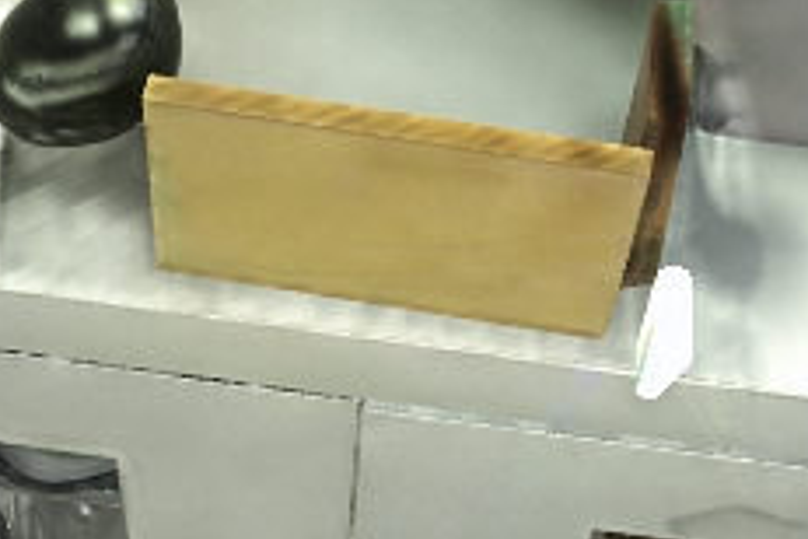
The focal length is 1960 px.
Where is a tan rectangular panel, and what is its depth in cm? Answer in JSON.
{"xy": [473, 183], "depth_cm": 74.8}
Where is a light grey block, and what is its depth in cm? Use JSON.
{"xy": [774, 82], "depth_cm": 84.2}
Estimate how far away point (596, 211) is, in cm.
75.0
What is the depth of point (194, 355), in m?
0.859
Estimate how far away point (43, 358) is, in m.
0.885
